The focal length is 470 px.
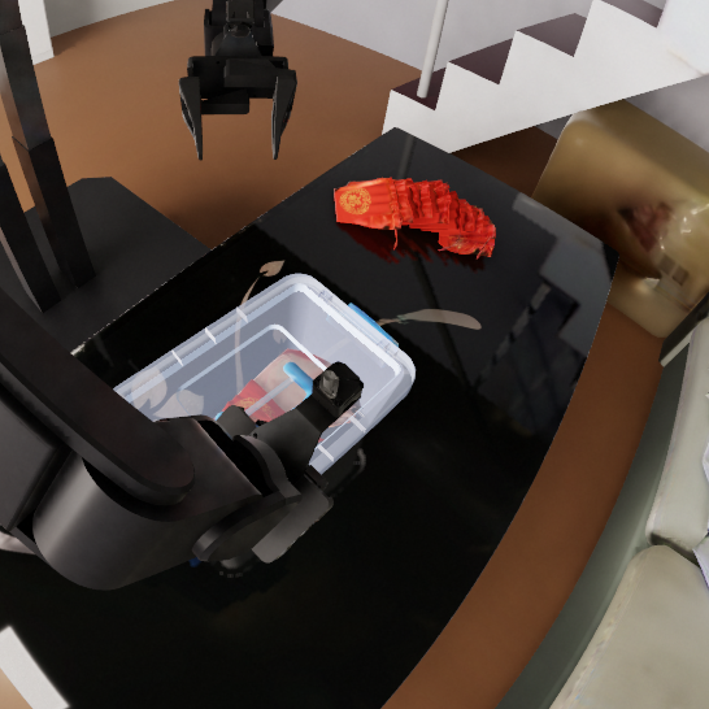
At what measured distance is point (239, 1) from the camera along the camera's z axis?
1.026 ft

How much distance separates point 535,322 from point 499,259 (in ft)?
0.477

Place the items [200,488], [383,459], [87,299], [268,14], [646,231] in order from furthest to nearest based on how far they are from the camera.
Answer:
[646,231] → [87,299] → [383,459] → [268,14] → [200,488]

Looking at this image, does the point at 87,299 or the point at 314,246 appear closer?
the point at 314,246

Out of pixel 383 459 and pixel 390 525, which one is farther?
pixel 383 459

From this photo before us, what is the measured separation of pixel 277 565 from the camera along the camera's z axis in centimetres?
49.7

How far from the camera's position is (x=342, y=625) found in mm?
473

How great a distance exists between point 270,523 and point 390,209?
62.5cm

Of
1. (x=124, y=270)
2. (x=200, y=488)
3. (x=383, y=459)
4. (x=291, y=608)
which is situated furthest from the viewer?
(x=124, y=270)

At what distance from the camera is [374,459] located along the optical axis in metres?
0.589

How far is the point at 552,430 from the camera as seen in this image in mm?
651

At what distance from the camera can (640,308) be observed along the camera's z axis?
1352 mm

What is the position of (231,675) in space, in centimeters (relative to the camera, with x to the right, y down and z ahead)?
(-11.4, 35.3, 41.9)

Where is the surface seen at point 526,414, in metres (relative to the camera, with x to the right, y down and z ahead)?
(0.250, 0.093, 0.659)

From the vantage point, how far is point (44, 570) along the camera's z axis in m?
0.426

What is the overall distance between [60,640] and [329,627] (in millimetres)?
297

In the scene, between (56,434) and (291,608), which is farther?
(291,608)

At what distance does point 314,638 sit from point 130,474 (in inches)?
15.97

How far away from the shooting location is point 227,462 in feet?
0.781

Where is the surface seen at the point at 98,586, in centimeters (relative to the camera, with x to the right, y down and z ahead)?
(-10.6, 10.8, 17.1)

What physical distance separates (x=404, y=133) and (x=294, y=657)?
3.420 ft

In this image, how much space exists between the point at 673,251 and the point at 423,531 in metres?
1.161

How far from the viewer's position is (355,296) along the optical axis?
725 mm
